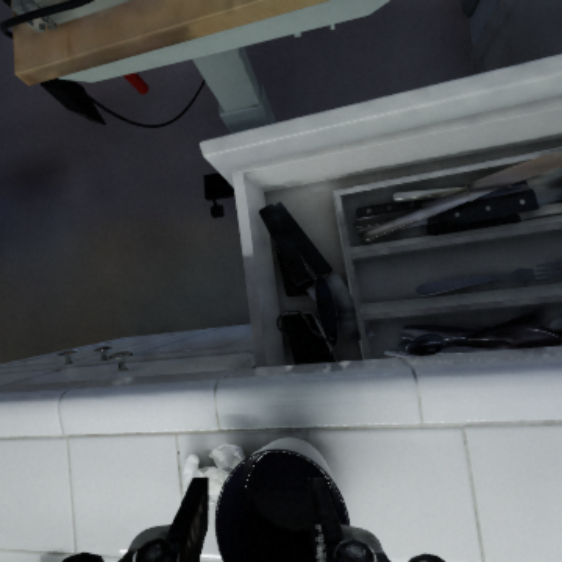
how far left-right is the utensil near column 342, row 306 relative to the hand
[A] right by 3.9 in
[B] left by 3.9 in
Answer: A
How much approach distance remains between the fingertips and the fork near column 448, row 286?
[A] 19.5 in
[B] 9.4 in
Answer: B
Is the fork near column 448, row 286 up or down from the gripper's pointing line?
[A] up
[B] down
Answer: A
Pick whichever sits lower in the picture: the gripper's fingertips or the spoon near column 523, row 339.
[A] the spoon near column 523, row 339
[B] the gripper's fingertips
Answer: B
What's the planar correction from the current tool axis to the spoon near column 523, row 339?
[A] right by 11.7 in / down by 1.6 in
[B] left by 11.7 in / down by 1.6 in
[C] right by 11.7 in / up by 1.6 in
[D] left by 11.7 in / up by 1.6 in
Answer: C
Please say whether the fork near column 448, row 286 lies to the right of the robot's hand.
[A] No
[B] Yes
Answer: B
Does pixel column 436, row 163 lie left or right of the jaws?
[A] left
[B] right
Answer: B
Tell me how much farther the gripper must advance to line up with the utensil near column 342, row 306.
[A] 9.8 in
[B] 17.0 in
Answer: A
